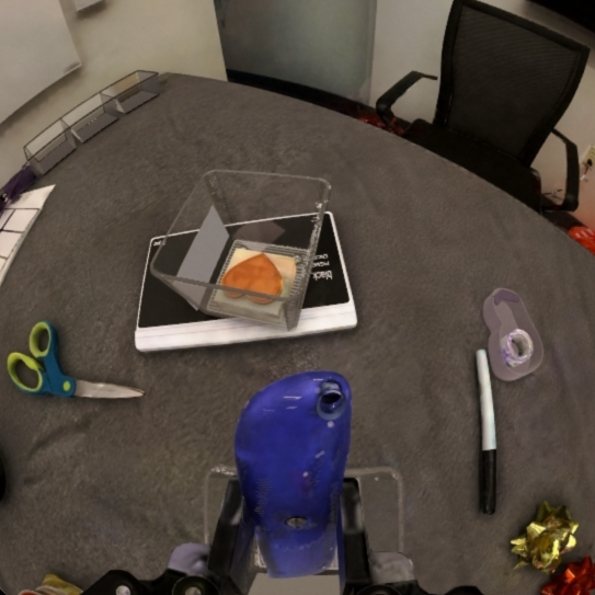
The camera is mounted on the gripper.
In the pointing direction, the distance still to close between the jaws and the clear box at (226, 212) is 19.3 cm.
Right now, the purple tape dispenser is 22.6 cm from the gripper tips.
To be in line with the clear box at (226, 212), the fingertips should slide 7.0 cm left.
